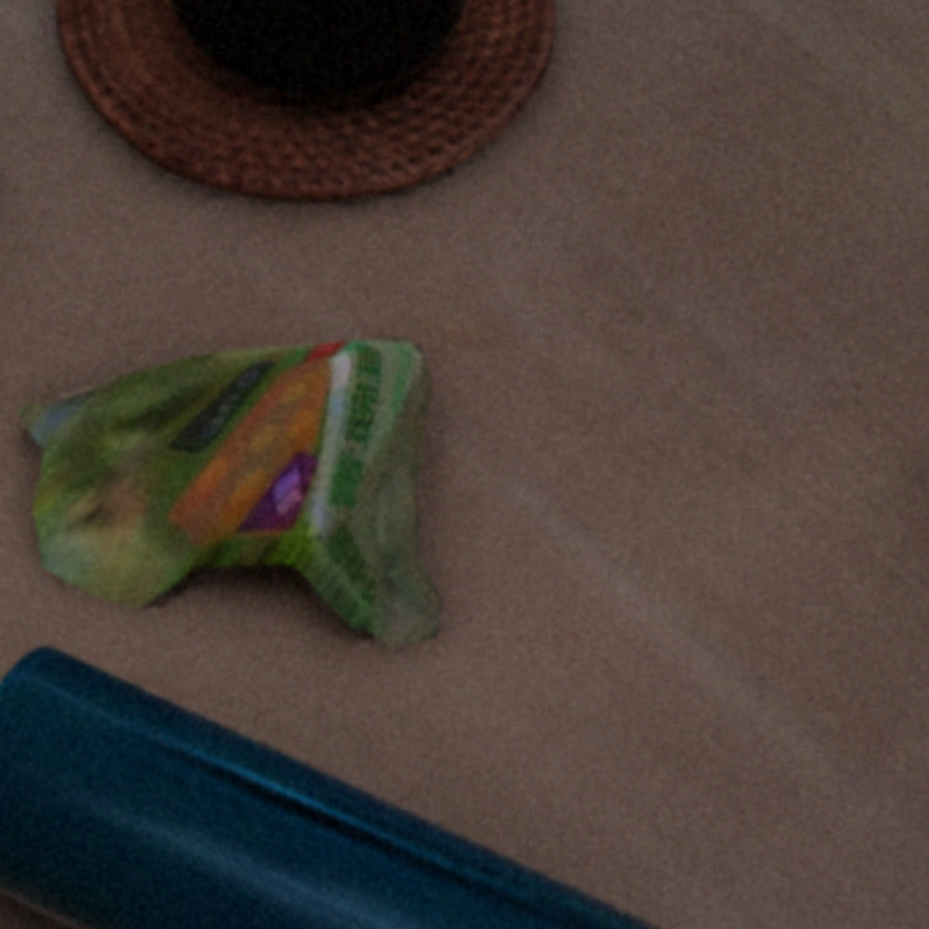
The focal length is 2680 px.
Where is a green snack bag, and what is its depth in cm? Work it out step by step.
Pixel: (336, 495)
Edges: (32, 512), (421, 489)
Size in pixels = √((421 − 32)² + (512 − 489)²) = 390 px
Actual size ≈ 11.0 cm
Distance from the camera = focal length × actual size / size in pixels = 2680 × 11.0 / 390 = 75.6 cm
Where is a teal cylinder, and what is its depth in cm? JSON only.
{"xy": [106, 771], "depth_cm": 65.4}
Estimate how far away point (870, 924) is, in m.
0.700
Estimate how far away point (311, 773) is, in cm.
66.4
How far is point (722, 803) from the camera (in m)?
0.719
